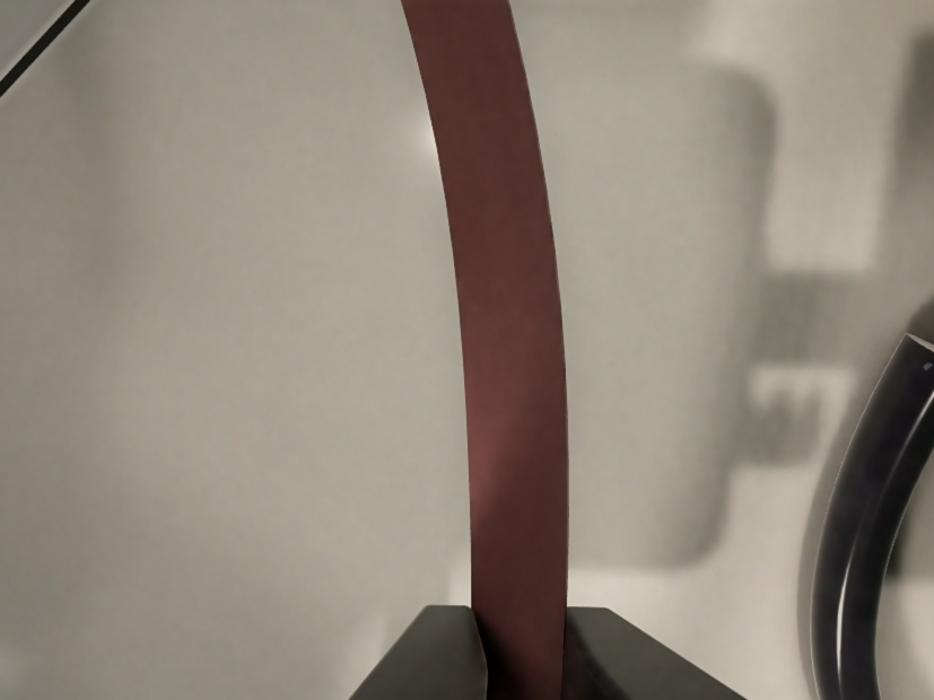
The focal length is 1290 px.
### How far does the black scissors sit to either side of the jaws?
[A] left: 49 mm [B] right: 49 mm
B

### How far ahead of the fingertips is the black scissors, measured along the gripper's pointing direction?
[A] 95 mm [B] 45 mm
B

